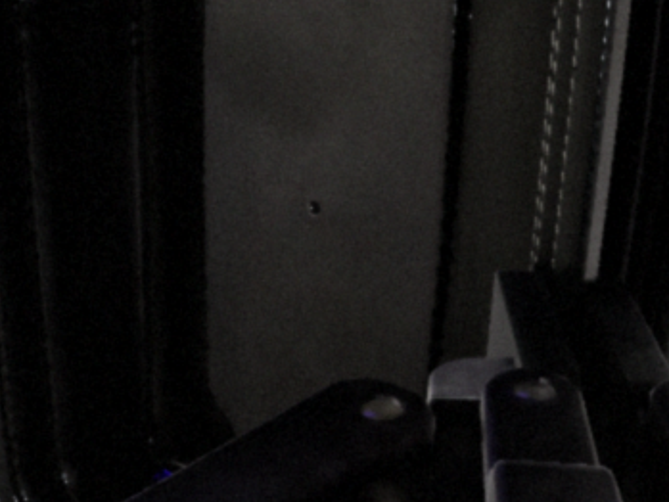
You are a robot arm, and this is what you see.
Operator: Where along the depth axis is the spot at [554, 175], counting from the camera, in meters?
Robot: About 0.159 m from the camera.
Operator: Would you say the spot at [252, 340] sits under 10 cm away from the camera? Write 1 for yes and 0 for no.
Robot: 0
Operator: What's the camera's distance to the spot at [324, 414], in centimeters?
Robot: Roughly 11.8 cm.
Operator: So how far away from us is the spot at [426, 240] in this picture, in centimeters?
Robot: Somewhere near 21.7 cm.
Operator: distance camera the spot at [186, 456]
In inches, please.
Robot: 11.2 in, roughly.
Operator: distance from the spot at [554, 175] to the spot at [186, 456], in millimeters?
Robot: It's about 160 mm.
